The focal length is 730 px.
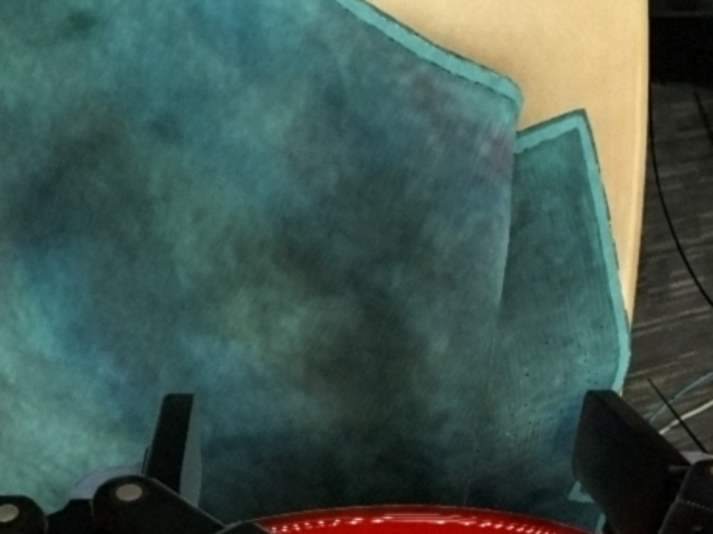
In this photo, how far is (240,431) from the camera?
0.164 meters

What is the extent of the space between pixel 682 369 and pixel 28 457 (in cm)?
136.0

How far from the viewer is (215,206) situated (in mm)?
151

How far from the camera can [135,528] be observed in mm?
92

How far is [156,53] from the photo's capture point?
0.468 feet

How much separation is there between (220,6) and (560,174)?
83mm

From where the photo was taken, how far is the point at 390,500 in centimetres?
17.3

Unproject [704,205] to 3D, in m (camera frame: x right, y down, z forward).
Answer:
(0.633, -0.129, 1.227)

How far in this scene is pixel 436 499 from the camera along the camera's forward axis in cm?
17.4

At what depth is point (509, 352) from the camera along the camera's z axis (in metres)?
0.173

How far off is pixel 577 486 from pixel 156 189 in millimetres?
130

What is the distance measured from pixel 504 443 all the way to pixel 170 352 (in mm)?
87

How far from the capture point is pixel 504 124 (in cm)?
15.1

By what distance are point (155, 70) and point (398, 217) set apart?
0.059m

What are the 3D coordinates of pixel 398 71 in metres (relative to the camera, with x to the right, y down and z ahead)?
(0.009, -0.040, 0.147)

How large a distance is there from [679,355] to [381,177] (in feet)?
4.311

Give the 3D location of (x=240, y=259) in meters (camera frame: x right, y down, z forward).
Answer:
(-0.025, -0.002, 0.153)

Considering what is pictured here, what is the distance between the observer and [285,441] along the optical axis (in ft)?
0.545
